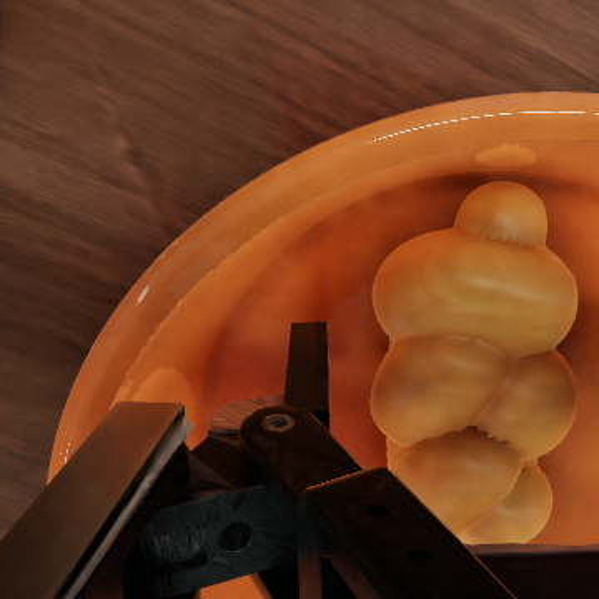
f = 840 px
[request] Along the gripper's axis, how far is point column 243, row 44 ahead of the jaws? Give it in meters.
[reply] 0.005 meters
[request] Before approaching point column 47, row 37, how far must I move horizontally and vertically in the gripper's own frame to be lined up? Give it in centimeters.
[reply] left by 7.9 centimeters, up by 6.2 centimeters
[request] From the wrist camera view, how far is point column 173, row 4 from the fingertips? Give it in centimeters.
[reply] 8.8 centimeters
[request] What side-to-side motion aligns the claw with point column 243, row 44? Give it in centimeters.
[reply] left by 4.4 centimeters
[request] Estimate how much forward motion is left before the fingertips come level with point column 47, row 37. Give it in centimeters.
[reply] 0.5 centimeters
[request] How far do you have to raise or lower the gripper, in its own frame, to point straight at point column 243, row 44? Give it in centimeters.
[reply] up by 6.1 centimeters
